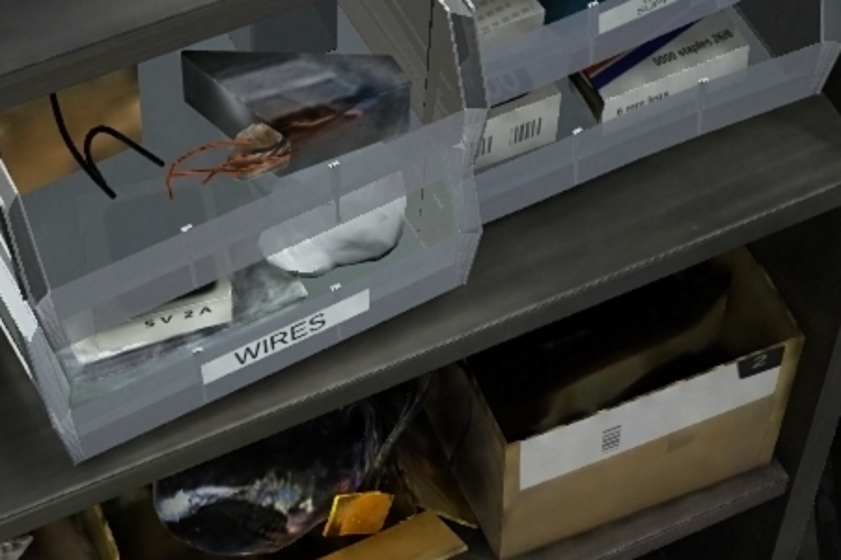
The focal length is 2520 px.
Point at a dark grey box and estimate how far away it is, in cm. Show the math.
Location: (304, 98)
Edge pixels: (199, 112), (410, 117)
Span in pixels = sqrt((410 - 199)^2 + (117 - 112)^2) = 211 px
Actual span: about 12.3 cm
Distance from the camera = focal length * actual span / span in pixels = 2520 * 12.3 / 211 = 146.9 cm
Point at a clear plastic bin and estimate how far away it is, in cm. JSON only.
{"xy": [558, 53], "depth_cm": 147.4}
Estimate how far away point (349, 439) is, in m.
1.732
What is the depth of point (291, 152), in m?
1.397
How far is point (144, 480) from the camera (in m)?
1.493
